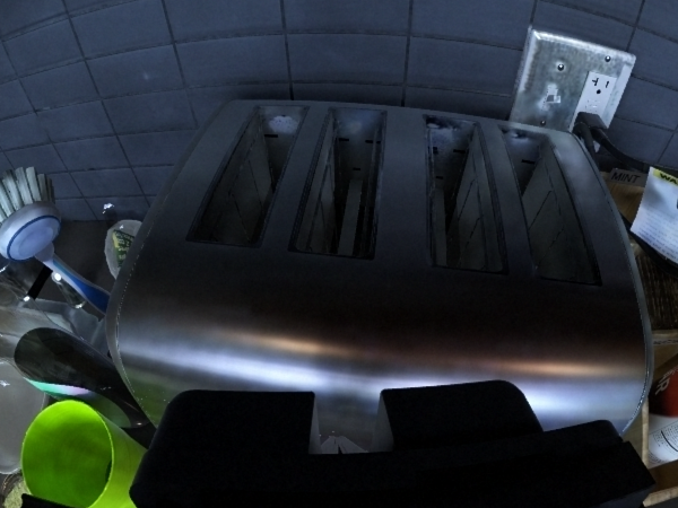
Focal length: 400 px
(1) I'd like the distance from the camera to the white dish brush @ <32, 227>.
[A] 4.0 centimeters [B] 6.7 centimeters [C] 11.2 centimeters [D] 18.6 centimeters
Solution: D
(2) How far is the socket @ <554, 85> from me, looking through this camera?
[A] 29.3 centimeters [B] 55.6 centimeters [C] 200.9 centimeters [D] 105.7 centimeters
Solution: A
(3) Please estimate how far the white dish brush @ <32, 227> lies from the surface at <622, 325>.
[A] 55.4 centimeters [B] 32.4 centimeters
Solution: B
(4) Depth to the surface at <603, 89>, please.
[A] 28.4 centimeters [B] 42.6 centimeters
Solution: A
